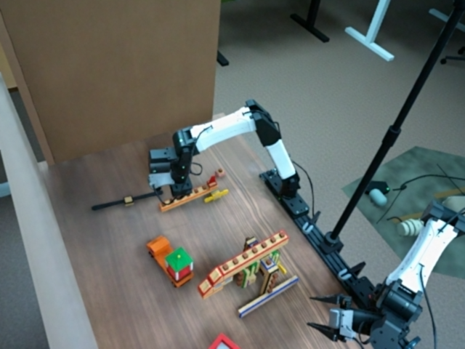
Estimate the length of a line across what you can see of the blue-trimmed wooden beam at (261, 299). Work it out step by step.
Actual size ≈ 22.7 cm
Edge pixels: (237, 315), (297, 278)
Size in pixels = √((297 - 237)² + (315 - 278)²) = 70 px
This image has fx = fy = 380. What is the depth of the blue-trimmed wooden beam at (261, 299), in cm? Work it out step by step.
Depth = focal length × actual size / size in pixels = 380 × 22.7 / 70 = 123.2 cm
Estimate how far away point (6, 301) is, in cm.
183.1
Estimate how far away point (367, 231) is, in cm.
231.9
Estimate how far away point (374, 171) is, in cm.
106.2
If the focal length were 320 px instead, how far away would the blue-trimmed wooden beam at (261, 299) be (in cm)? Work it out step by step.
Depth = focal length × actual size / size in pixels = 320 × 22.7 / 70 = 103.8 cm
